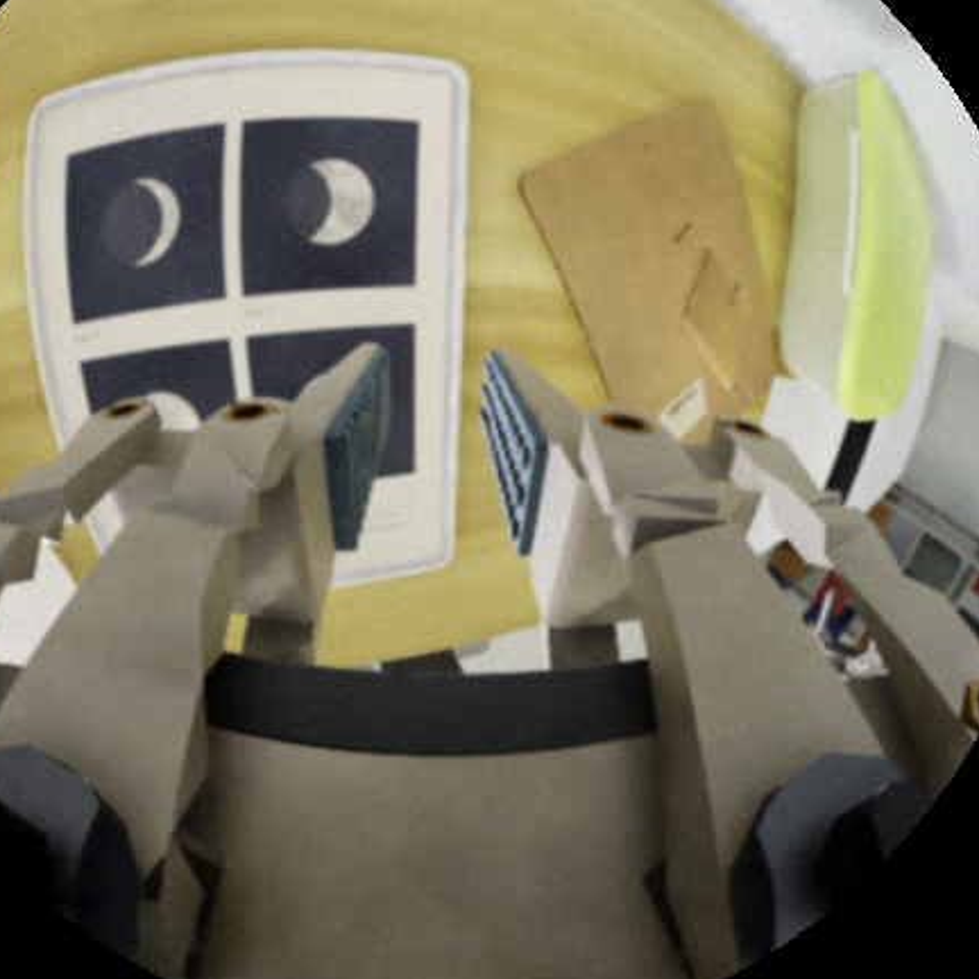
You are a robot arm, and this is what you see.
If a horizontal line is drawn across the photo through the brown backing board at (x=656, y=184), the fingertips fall below it.
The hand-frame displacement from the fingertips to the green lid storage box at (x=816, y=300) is 26 cm to the right, 3 cm up and 12 cm forward.
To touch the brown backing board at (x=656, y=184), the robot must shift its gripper 11 cm to the right, 8 cm up and 10 cm forward.
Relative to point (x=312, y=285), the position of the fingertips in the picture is lower.
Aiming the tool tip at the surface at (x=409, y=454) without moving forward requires 1 cm to the left and 5 cm down.
